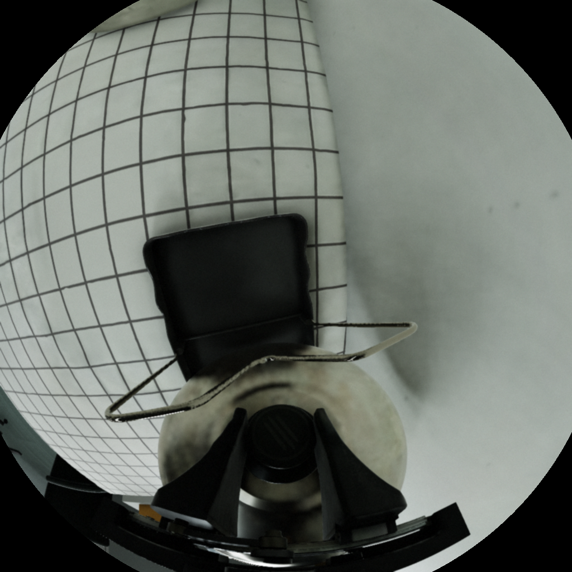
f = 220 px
[request] Side offset from my fingertips to the black rack at [243, 270]? (Unit: cm)
[reply] 3.6 cm to the left
[request] How far in front of the tool tip does the black rack at [243, 270] sit along the approach axis, ignoring sideways offset? (Unit: cm)
[reply] 10.9 cm
[request] how much up/down does the arm need to go, in the tool frame, to face the black rack at [243, 270] straight on
(Unit: cm)
[reply] 6.2 cm up
